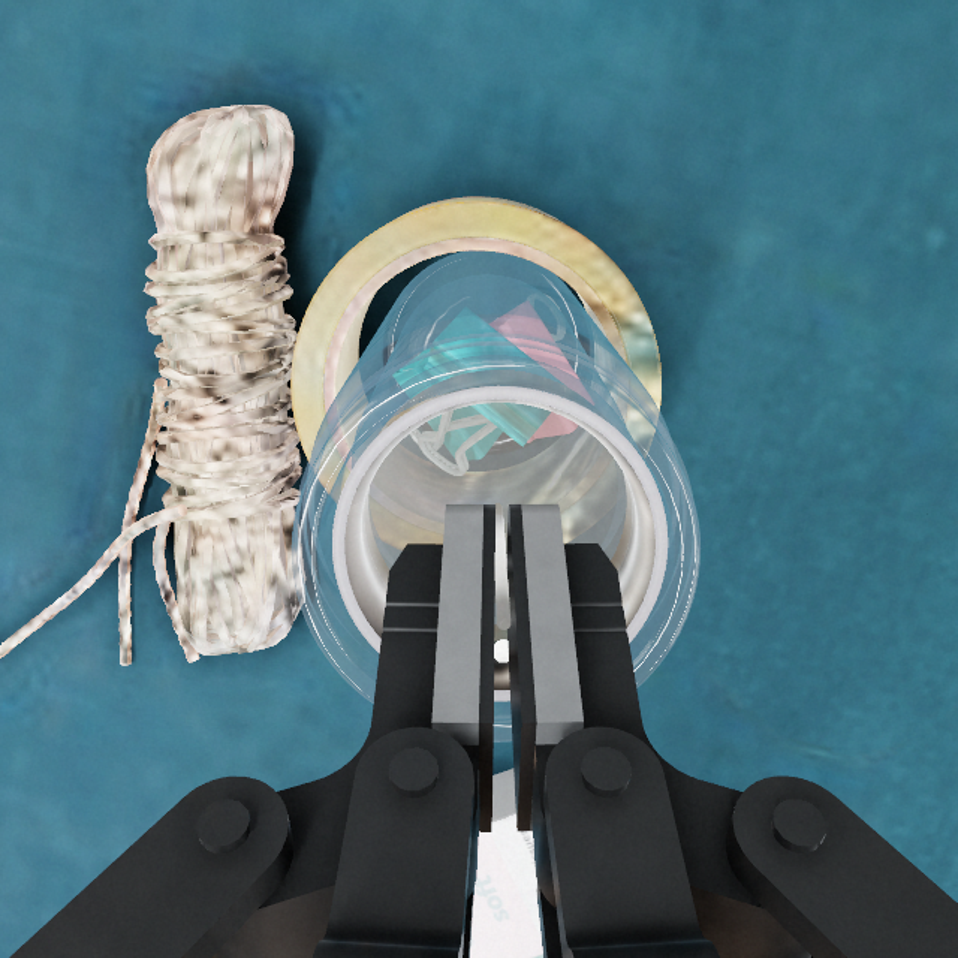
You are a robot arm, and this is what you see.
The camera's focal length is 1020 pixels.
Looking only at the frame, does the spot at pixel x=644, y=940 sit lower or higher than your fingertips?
lower
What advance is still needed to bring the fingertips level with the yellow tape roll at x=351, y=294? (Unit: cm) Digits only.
14.0
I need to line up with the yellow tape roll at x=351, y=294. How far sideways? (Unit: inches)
left by 1.4
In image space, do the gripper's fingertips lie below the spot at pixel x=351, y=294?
yes
